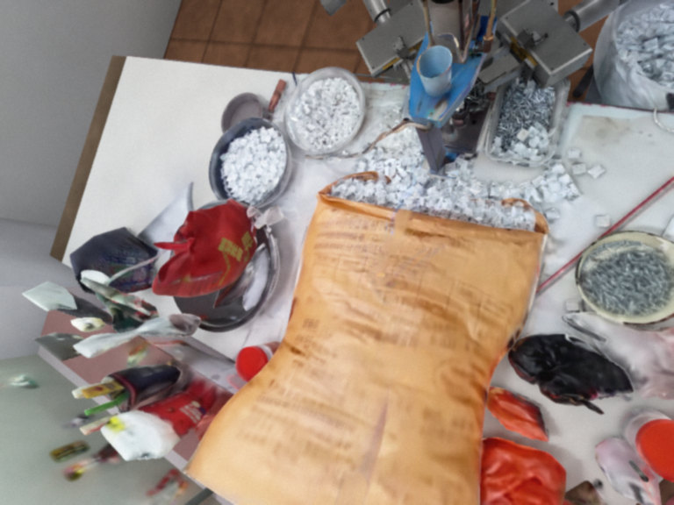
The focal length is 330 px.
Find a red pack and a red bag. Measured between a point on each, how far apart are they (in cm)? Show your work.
Red pack: at (154, 441), depth ≈ 64.2 cm
Red bag: at (216, 236), depth ≈ 79.2 cm
Offset in the image plane ≈ 41.0 cm
Depth offset = 79.2 − 64.2 = 15.0 cm
Total distance = √(offset in the image plane² + depth offset²) = √(41.0² + 15.0²) = 43.7 cm
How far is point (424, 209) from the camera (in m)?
0.788
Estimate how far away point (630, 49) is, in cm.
73.8
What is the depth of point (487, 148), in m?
0.749
